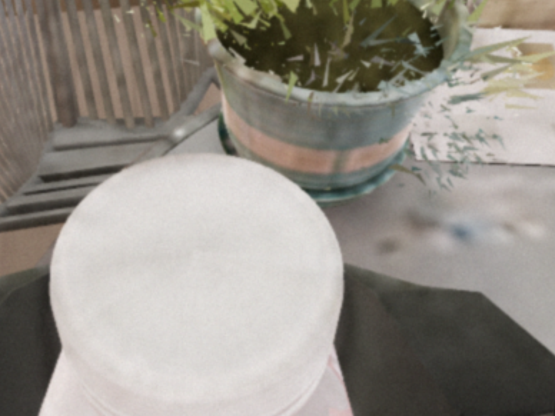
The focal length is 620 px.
I want to know how far pixel <263, 85> is from the chair located at <75, 155>. Tell me briefly.
Straight line: 51.8 cm.
In this image, which is closer: the blue green plant pot located at <341, 63> or pixel <548, 383>? Tell me briefly.
Pixel <548, 383> is closer to the camera.
Estimate the distance that separates pixel <229, 353> and the blue green plant pot located at <341, 63>. Tell me briefly.
approx 30.6 cm
What's the camera's distance to pixel <73, 298>? Tell me briefly.
It's 8.0 cm away.
Can you see whether the chair located at <75, 155> or pixel <73, 288> is farther from the camera? Tell me briefly.
The chair located at <75, 155> is the more distant one.
